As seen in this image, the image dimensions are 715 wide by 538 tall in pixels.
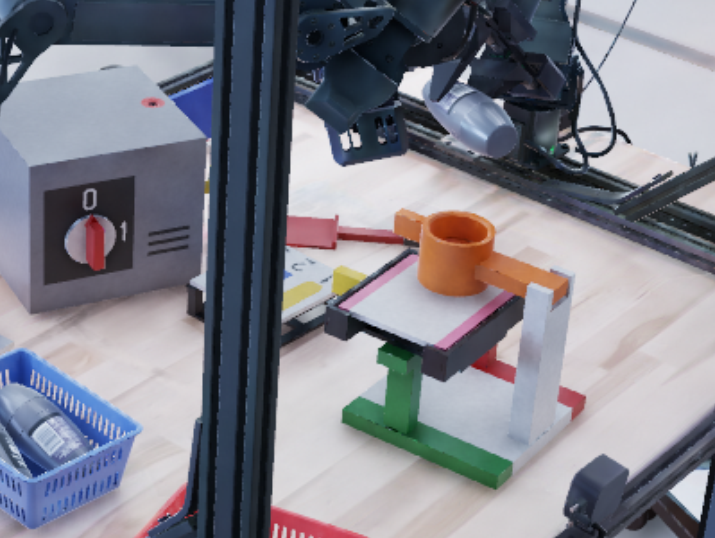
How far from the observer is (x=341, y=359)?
1829 millimetres

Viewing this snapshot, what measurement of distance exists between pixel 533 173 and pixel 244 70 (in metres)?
1.08

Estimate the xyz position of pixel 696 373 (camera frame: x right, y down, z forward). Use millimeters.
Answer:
(300, 93, 1852)

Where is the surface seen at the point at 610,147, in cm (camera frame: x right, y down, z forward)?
(25.1, -12.0, 207.3)

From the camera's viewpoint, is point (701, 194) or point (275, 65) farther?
point (701, 194)

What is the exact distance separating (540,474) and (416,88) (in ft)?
2.38

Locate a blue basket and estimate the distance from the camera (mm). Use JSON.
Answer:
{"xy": [29, 506], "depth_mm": 1568}

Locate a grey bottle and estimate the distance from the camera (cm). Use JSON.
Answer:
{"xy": [452, 113], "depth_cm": 176.0}

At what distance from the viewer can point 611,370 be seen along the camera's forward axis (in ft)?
6.06

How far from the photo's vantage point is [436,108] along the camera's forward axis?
5.853 ft

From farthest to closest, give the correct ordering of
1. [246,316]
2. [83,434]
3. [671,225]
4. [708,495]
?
1. [708,495]
2. [671,225]
3. [83,434]
4. [246,316]

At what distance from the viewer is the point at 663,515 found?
294.1 centimetres

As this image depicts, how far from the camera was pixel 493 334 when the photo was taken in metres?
1.67

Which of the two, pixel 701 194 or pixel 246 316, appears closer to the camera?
pixel 246 316

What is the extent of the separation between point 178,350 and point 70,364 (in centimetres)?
9.5

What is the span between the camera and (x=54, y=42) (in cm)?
133.7

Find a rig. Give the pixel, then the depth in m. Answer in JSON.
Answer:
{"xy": [522, 404], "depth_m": 1.693}

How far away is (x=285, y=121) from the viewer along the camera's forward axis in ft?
3.56

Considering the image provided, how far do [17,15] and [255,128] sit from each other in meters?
0.29

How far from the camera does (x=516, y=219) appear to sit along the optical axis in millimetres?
2076
